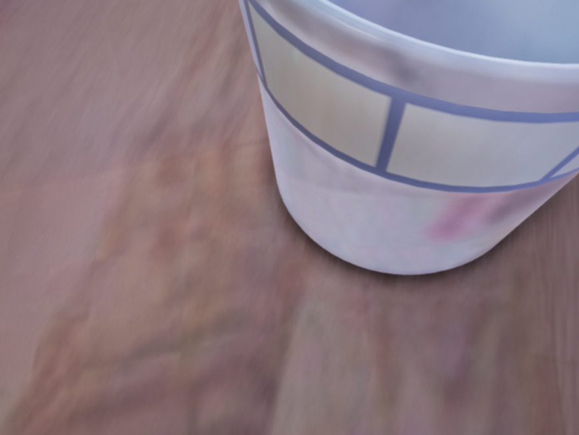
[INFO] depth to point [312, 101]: 3 inches.
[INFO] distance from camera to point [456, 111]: 3 inches.
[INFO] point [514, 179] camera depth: 4 inches.
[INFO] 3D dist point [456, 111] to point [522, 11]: 3 inches.
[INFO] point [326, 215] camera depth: 5 inches.
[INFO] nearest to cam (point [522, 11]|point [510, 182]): Point [510, 182].
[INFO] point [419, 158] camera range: 3 inches.
